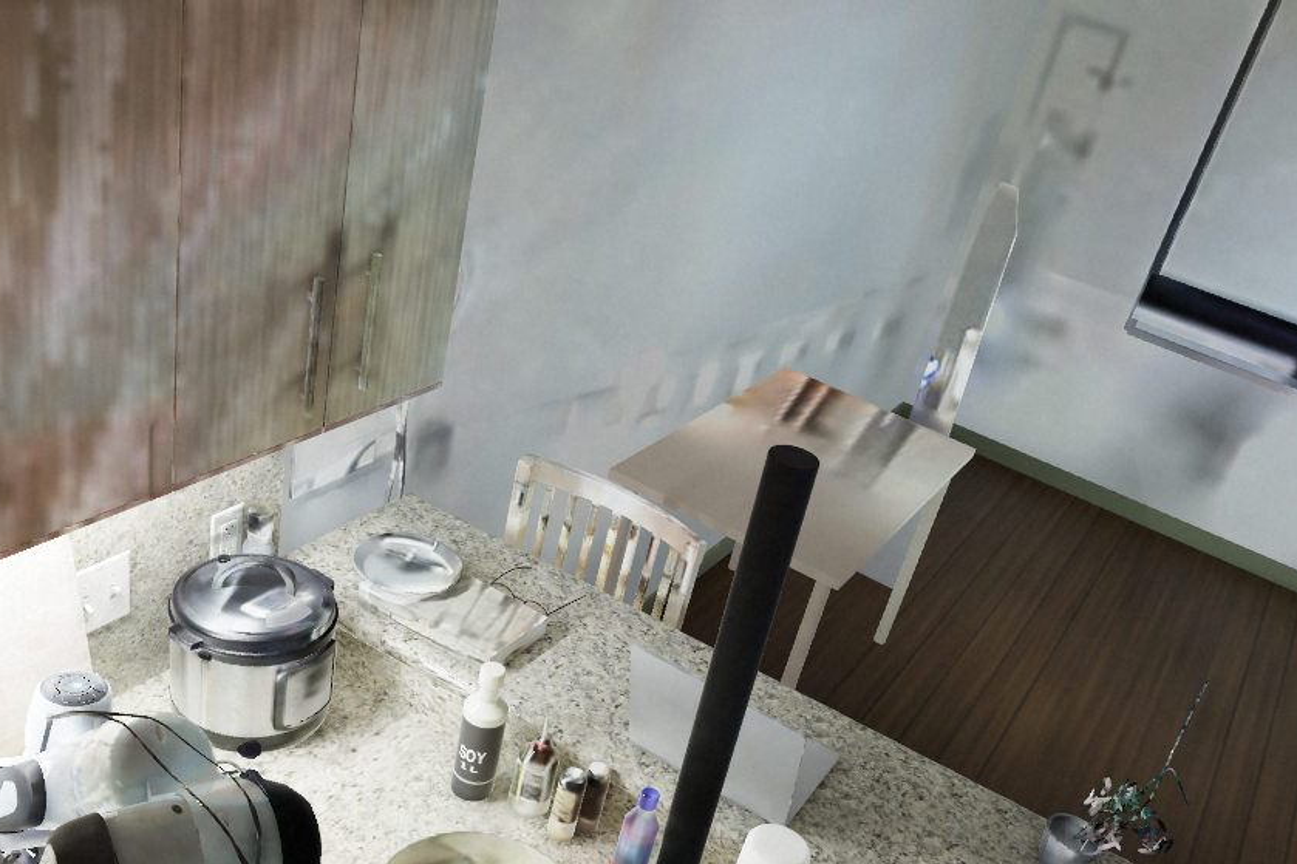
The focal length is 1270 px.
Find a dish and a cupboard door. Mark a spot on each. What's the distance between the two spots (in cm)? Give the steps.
Dish: at (402, 558), depth ≈ 219.1 cm
Cupboard door: at (435, 118), depth ≈ 153.9 cm
Gap in the image plane ≈ 54.2 cm
Depth gap = 219.1 - 153.9 = 65.2 cm
Total distance = √(gap in the image plane² + depth gap²) = √(54.2² + 65.2²) = 84.8 cm
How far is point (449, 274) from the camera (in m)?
1.709
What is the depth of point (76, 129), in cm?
112.6
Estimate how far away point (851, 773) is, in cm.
204.1
